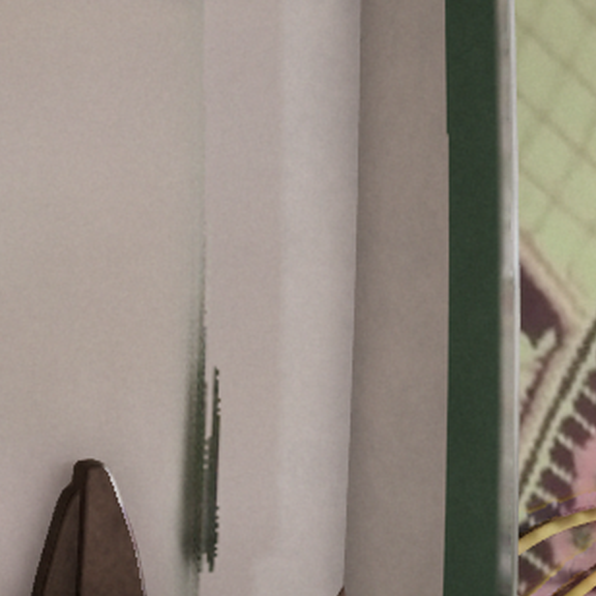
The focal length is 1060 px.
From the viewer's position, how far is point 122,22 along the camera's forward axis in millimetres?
220

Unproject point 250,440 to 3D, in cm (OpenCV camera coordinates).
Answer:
(-1.0, 3.1, 22.9)

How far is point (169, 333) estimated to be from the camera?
22.2 cm

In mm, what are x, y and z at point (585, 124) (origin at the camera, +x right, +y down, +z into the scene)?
(75, -45, 282)

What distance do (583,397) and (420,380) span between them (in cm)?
7.6

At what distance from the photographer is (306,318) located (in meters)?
0.236

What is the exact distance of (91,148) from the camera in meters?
0.216

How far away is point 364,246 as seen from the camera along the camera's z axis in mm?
239

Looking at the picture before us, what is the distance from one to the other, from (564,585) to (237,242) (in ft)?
0.420

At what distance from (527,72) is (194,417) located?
0.409 ft

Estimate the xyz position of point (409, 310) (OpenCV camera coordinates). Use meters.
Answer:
(0.024, 0.003, 0.225)

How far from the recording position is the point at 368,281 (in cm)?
23.7

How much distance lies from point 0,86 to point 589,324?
0.524 feet

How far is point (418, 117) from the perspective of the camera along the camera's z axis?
0.225 m

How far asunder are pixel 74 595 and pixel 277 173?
99 mm

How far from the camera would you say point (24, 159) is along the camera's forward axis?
0.210 meters

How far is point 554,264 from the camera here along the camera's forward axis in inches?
10.85

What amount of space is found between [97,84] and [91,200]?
0.023m
